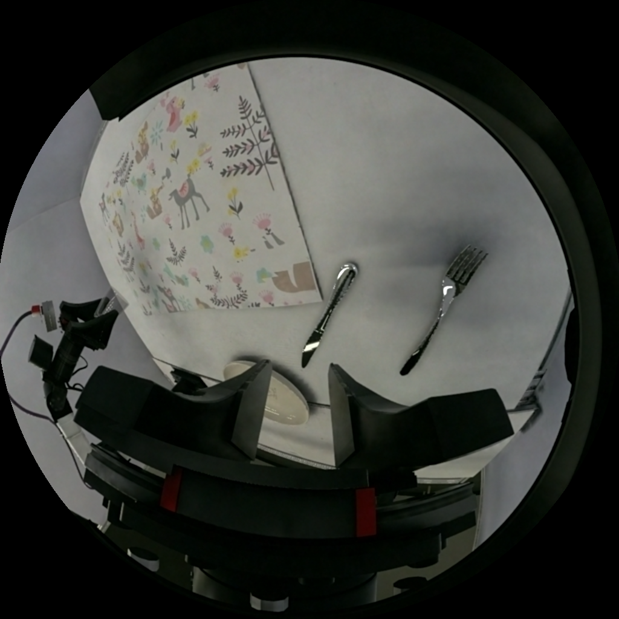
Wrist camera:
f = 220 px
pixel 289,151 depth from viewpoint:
0.164 meters
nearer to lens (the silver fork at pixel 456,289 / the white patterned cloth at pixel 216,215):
the silver fork
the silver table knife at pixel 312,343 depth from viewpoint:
0.287 meters
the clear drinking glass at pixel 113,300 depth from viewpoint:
0.307 meters
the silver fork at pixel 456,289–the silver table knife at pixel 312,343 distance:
0.190 meters
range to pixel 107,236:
0.379 meters
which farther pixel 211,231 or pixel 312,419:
pixel 312,419
